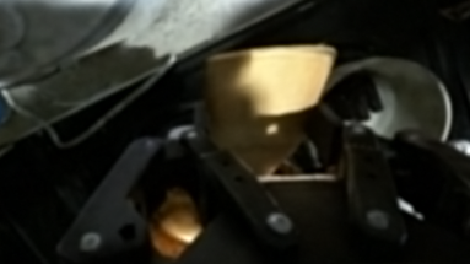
[request] Tell me the sideways offset of the cord at (71, 143) relative to the end effector. Reply in plain English.
[reply] The side-to-side move that centers the gripper on the cord at (71, 143) is 20.4 centimetres left.
[request] What's the approach distance from the fingertips to the cord at (71, 143)? Reply in plain English.
[reply] Only counting the approach direction, the cord at (71, 143) is forward of the fingertip plane by 17.4 centimetres.
[request] Is the cord at (71, 143) higher or lower than the gripper's aim point in the wrist camera, and by what distance? Reply in plain English.
[reply] Relative to where the jaws point in the wrist view, the cord at (71, 143) is 12.9 centimetres down.
